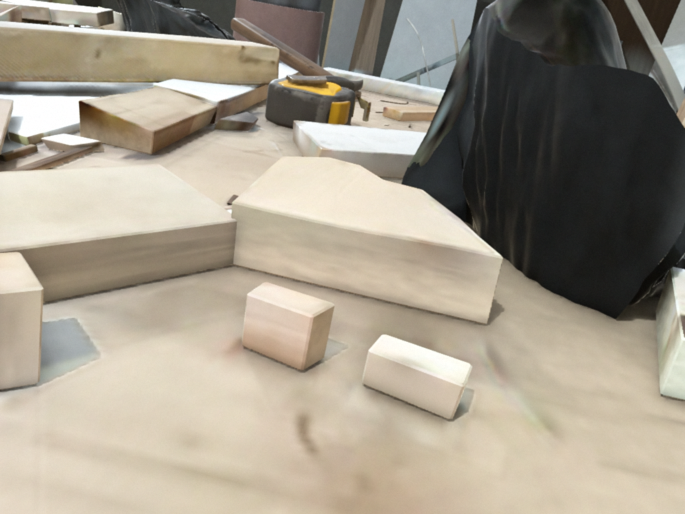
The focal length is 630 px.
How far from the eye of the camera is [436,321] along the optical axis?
0.873ft

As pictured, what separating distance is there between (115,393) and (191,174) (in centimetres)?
23.6

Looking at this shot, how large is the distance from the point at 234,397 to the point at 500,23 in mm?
250

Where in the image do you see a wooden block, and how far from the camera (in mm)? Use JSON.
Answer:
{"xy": [166, 116], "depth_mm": 460}

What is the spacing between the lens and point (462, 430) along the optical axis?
0.652 ft

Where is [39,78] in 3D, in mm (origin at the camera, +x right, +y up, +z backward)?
(-243, 143, -505)

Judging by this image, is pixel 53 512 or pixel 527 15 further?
pixel 527 15

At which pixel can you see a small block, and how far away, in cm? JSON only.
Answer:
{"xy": [303, 332], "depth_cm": 20.8}

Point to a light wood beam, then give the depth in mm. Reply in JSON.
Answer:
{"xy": [178, 61], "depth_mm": 587}

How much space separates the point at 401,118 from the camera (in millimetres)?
719

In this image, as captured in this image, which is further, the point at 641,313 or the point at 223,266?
the point at 641,313

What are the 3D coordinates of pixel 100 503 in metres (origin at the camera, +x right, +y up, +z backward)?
(-0.057, -0.058, -0.149)

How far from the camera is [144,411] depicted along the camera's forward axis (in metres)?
0.181

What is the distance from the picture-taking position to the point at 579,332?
27.9cm

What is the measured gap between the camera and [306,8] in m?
1.206

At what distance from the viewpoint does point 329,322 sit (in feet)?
0.710

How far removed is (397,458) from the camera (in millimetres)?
181

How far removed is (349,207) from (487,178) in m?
0.100

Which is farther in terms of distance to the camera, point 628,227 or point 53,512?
point 628,227

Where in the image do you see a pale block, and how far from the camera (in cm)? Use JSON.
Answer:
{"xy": [405, 226], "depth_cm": 27.6}
